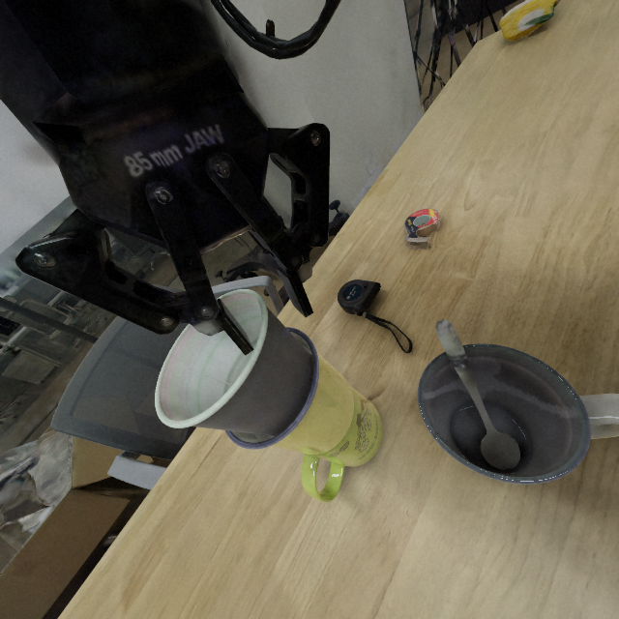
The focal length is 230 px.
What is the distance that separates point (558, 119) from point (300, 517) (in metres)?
0.77

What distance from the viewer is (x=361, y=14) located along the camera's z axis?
3.956 ft

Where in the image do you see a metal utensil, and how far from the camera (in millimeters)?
(500, 455), 204 millimeters

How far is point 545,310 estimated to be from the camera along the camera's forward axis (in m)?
0.27

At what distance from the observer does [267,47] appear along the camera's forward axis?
0.17 m

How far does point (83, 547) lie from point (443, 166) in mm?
1782

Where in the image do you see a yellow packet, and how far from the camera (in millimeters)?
(525,18), 637 millimeters

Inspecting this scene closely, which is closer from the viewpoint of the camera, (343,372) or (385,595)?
(385,595)

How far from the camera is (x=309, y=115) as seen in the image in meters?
1.19

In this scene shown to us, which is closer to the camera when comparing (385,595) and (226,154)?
(226,154)

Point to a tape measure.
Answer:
[357, 293]

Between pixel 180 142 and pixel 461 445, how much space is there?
0.32 metres

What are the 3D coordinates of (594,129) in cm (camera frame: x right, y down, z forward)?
(45.5, -28.8, 36.6)

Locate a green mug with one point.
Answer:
(351, 454)

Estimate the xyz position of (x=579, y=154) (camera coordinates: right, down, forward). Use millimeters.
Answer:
(418, -240, 355)

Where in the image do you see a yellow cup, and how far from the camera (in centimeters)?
(337, 399), 19.0 centimeters

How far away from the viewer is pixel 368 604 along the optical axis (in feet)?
0.69

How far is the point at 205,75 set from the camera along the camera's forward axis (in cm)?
7.5

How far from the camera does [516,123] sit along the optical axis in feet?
1.53

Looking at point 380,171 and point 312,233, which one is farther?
point 380,171

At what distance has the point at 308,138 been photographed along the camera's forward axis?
0.354ft

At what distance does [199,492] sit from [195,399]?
32.3cm

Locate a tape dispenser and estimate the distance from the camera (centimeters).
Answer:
(434,221), 40.7 centimeters
